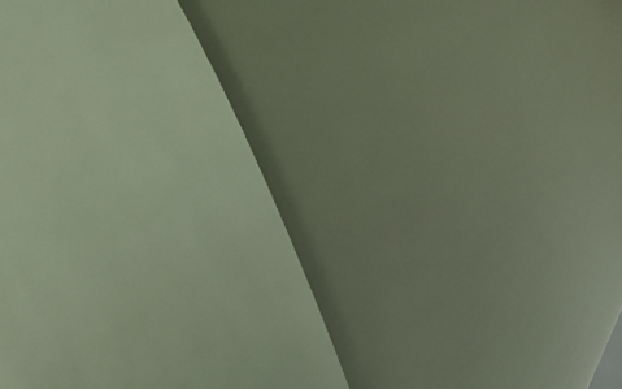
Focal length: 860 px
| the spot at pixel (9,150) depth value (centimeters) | 12.5 |
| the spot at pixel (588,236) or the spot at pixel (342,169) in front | spot at pixel (342,169) |
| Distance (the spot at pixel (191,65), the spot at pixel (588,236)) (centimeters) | 21.6 |
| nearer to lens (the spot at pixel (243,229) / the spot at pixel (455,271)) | spot at pixel (243,229) |
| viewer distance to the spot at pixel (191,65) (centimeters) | 15.2 |
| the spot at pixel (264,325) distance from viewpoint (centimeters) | 14.9 |
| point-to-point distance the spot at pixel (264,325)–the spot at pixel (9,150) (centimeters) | 5.0 |
